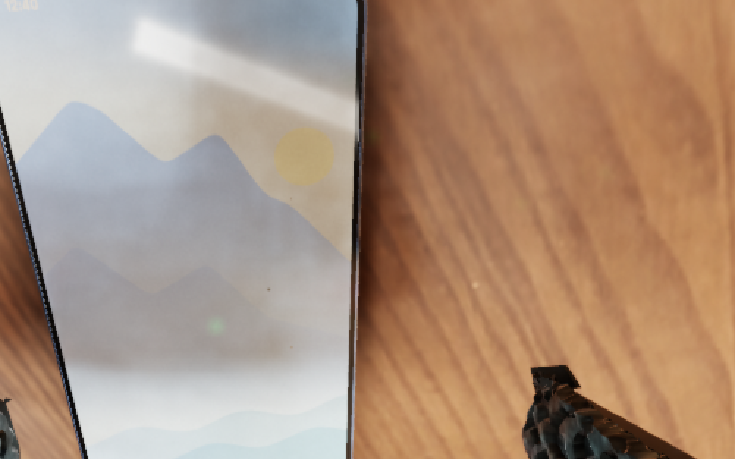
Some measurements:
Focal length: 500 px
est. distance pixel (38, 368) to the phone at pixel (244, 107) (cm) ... 9
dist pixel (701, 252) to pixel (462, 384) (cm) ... 7
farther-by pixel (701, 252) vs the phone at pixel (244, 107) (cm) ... 6
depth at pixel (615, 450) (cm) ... 8
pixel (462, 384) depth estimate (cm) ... 16
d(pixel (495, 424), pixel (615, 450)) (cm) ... 9
